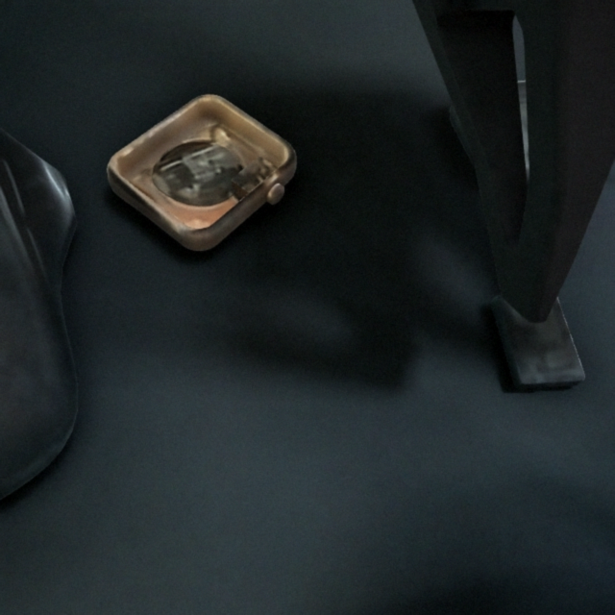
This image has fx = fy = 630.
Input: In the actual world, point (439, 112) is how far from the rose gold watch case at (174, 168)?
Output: 8.8 cm.
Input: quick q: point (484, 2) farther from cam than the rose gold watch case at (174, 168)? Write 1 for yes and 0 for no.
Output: 0
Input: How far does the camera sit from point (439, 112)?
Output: 20.6 cm.
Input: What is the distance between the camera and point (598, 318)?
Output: 17.2 cm.
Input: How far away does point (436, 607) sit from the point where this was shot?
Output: 13.3 cm.
